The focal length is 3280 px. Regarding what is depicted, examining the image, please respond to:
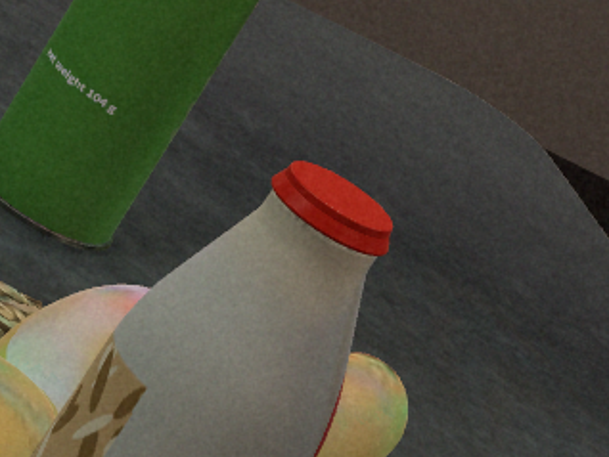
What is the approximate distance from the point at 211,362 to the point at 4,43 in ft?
2.700

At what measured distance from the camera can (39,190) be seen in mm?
1313

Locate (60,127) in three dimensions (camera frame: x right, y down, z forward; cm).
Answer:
(-9.7, -4.0, 130.6)

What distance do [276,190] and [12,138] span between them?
0.615 metres

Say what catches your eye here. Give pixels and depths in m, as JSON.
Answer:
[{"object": "green chips can", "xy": [112, 140], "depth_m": 1.307}]

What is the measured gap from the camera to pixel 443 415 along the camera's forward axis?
140.4 centimetres

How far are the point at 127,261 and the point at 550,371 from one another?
0.922ft

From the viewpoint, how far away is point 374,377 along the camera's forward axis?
1.034 m

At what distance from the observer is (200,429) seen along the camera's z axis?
0.711 meters

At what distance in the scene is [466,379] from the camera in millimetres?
1466

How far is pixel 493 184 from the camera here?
179.5 centimetres

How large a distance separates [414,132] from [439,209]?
0.116m

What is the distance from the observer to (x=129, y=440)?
2.347 ft

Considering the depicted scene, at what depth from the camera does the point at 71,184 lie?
4.303 feet

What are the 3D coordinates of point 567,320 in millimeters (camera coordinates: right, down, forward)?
(131, 46, 1643)
